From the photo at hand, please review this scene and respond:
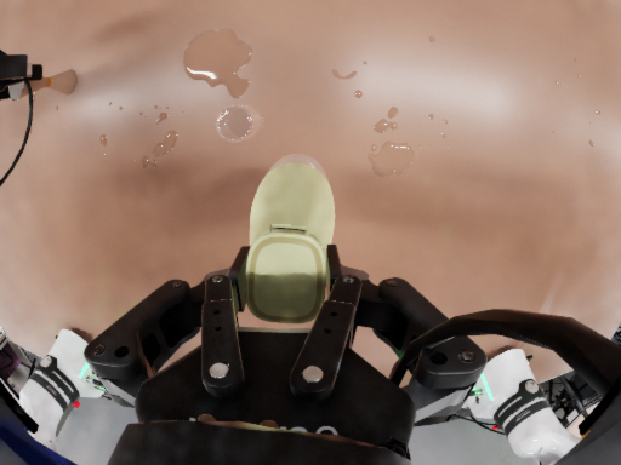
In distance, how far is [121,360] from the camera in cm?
7.1

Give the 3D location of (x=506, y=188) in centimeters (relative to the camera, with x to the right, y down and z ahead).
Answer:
(30.9, -7.0, 36.7)

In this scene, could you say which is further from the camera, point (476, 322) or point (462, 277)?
point (462, 277)

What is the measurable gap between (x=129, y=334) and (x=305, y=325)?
41.3 cm

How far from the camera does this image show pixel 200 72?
12.11 inches

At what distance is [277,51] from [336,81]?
8.5 centimetres

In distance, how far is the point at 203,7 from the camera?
10.68 inches

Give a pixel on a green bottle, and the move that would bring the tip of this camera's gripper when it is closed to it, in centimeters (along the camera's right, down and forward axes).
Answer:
(297, 286), offset (0.7, 1.0, -3.4)

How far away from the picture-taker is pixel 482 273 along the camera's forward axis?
1.409ft

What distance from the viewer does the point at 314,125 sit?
0.341 metres

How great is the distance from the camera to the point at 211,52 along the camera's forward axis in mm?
297

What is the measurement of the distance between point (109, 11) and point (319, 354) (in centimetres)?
51.5

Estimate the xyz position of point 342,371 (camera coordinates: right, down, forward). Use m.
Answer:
(0.010, 0.041, 0.077)

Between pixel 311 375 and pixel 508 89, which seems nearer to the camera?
pixel 311 375

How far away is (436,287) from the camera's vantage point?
0.440 meters

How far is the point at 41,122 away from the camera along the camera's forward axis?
318 mm

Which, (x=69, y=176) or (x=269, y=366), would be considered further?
(x=69, y=176)

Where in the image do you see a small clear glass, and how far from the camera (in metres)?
[244,128], 0.287 metres

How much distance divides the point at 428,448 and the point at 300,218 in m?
1.436
